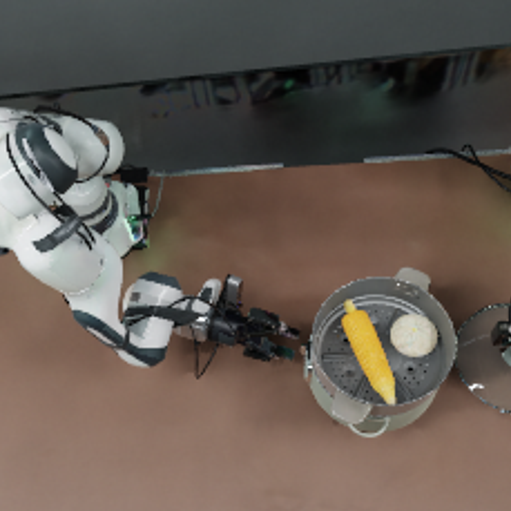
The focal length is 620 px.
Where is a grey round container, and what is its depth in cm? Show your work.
Pixel: (400, 295)
Edges: (314, 368), (450, 322)
Size in pixels = √((450 - 314)² + (368 - 322)²) = 144 px
Actual size ≈ 25.4 cm
Distance from the camera = focal length · actual size / size in pixels = 620 · 25.4 / 144 = 109.4 cm
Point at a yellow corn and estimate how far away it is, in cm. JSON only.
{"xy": [378, 378], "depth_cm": 109.6}
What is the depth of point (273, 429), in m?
1.266
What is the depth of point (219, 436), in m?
1.278
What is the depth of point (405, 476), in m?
1.190
